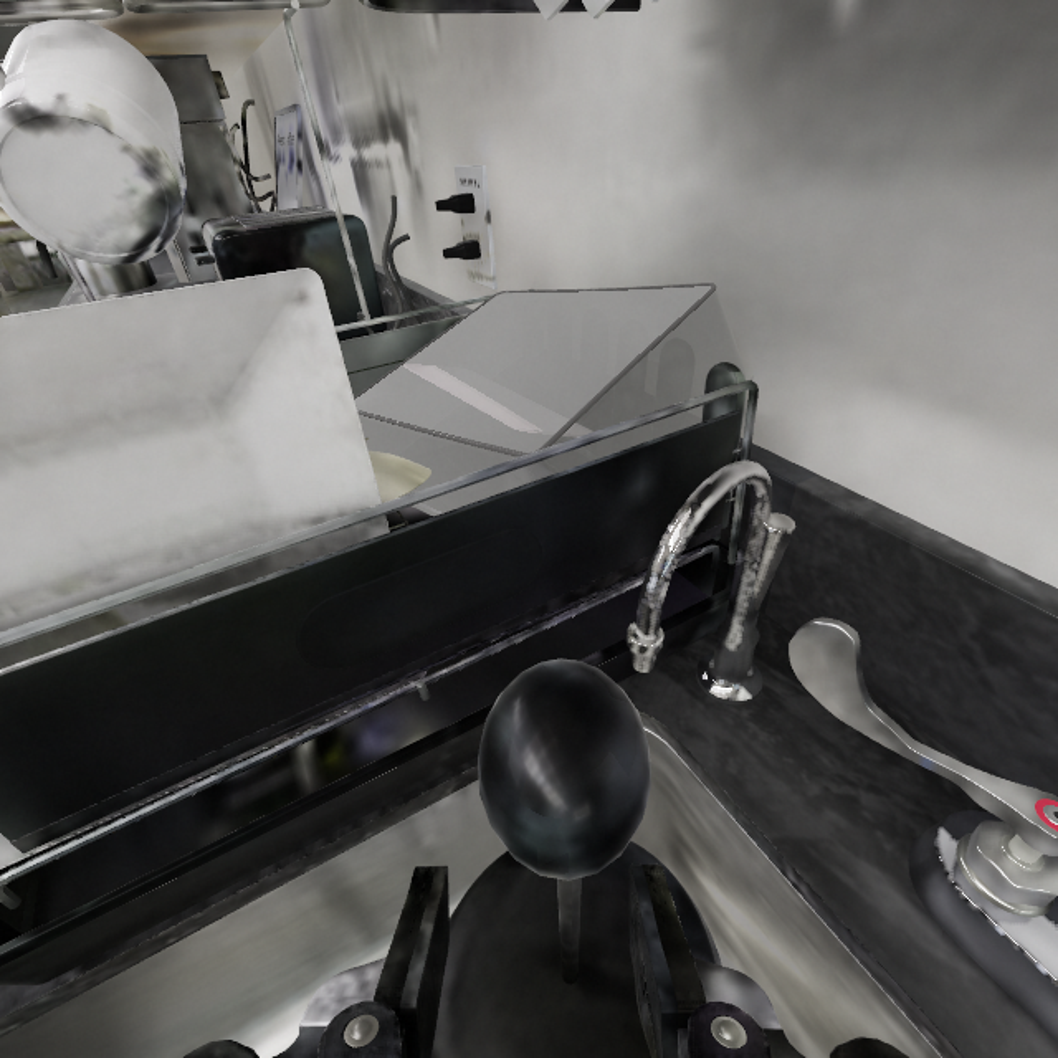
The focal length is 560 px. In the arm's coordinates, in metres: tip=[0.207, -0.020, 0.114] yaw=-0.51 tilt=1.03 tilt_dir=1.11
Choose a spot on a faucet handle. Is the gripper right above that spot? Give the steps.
Faucet handle: at (827, 671)
Going straight down, the gripper lands at: (549, 978)
Gap right in the image ≈ 0.121 m
Gap up in the image ≈ 0.102 m
Image right, in the arm's axes = (cos(yaw), sin(yaw)) = (cos(-0.51), sin(-0.51)) = (0.873, -0.488)
Image up, in the arm's axes = (-sin(yaw), cos(yaw)) = (0.488, 0.873)
Move = gap right × image right + gap up × image up = 0.121 × (0.873, -0.488) + 0.102 × (0.488, 0.873) = (0.155, 0.030) m
Target = tip + move = (0.207, -0.020) + (0.155, 0.030) = (0.362, 0.010) m
Length of the move = √(0.155² + 0.030²) = 0.158 m
Lined up (within 0.02 m)? 0.158 ≥ 0.02, so no
